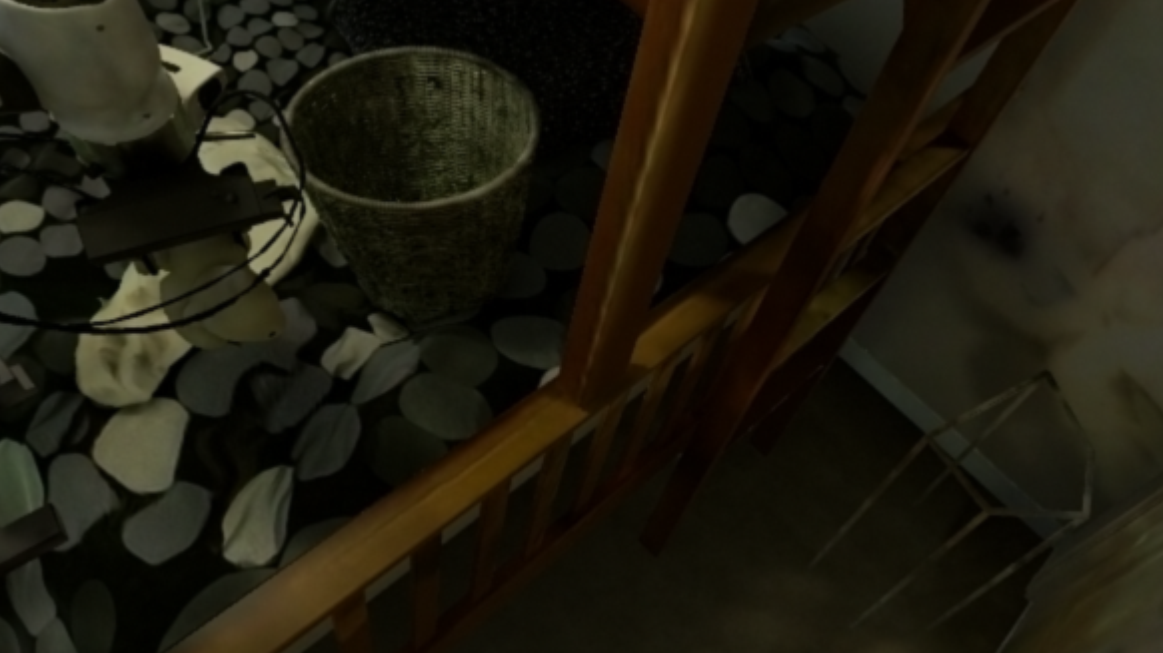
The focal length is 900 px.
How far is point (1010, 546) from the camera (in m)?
2.179
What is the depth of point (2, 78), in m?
0.624
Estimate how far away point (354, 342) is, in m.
1.141
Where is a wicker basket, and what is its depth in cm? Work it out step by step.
Location: (450, 252)
Edges: (394, 48), (465, 311)
Apparent size = √((465 - 394)² + (311 - 48)²) = 272 px
Actual size ≈ 33.4 cm
Distance from the camera = focal length · actual size / apparent size = 900 · 33.4 / 272 = 110.5 cm
